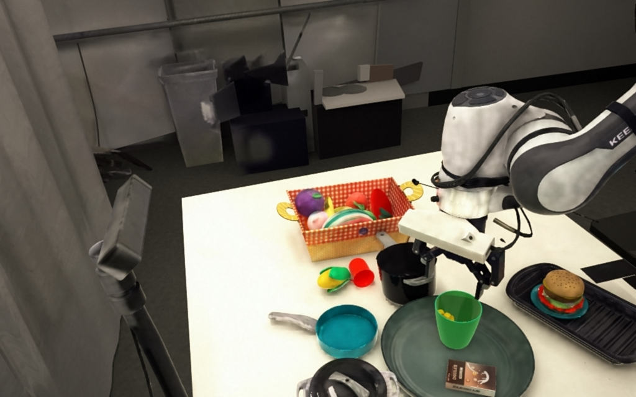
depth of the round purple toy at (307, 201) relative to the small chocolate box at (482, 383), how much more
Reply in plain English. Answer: From the viewpoint, the round purple toy at (307, 201) is farther than the small chocolate box at (482, 383) by approximately 33.8 cm.
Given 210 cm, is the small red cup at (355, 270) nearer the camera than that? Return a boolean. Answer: true
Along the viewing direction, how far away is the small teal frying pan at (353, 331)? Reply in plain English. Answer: From where the picture was taken, the small teal frying pan at (353, 331) is about 91.2 cm away.
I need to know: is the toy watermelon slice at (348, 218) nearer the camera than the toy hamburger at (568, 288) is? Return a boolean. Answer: false
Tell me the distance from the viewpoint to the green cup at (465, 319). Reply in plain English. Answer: From where the picture was taken, the green cup at (465, 319) is about 88.0 cm away.
